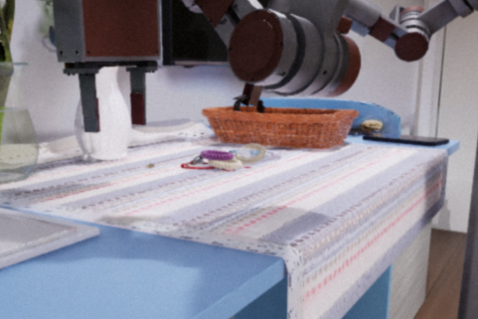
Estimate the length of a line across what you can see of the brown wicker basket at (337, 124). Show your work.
Physical size ≈ 28.5 cm
Edge pixels: (209, 124), (349, 129)
Size in the image = √((349 − 209)² + (129 − 124)²) = 140 px
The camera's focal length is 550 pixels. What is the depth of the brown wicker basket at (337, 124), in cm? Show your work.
Distance = focal length × physical size / size in the image = 550 × 28.5 / 140 = 112.0 cm
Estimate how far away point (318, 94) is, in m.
0.614
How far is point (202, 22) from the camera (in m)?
1.213
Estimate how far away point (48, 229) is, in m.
0.502
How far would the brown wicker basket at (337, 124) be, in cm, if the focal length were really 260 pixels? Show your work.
Distance = focal length × physical size / size in the image = 260 × 28.5 / 140 = 52.9 cm
